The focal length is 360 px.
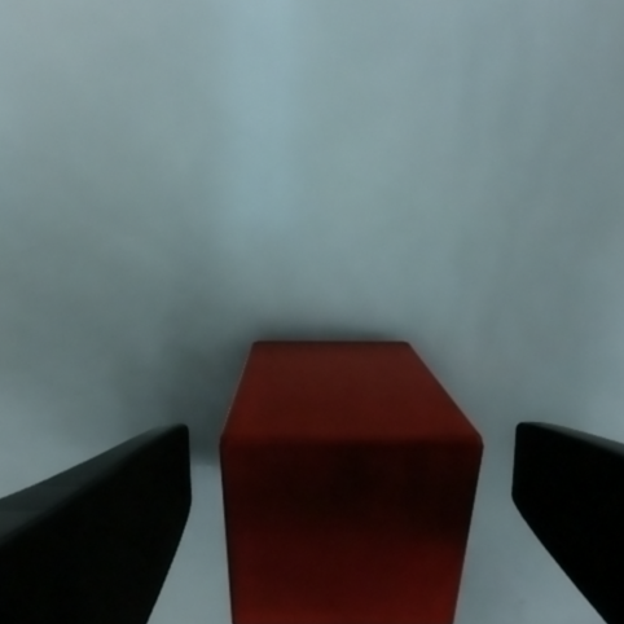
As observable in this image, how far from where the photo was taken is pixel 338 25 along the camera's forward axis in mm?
89

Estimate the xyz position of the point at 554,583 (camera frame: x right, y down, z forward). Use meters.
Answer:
(0.095, 0.107, 0.146)

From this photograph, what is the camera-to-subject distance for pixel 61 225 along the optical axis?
0.330ft

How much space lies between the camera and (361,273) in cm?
10.7

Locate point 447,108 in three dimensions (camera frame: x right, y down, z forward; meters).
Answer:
(0.035, -0.054, 0.095)

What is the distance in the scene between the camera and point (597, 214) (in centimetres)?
10.5

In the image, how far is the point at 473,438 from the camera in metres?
0.07

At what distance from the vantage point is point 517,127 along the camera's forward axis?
0.319ft

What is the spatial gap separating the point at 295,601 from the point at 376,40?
13.1 centimetres

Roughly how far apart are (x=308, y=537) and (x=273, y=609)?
0.82 inches

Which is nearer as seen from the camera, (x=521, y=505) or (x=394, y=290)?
(x=521, y=505)

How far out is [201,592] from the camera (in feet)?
0.47

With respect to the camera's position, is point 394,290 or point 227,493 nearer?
point 227,493

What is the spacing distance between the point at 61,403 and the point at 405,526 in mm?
111

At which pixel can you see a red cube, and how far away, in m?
(337, 468), 0.067 m

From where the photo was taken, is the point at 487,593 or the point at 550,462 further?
the point at 487,593

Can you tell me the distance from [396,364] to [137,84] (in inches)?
3.89

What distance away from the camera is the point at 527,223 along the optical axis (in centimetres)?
10.5
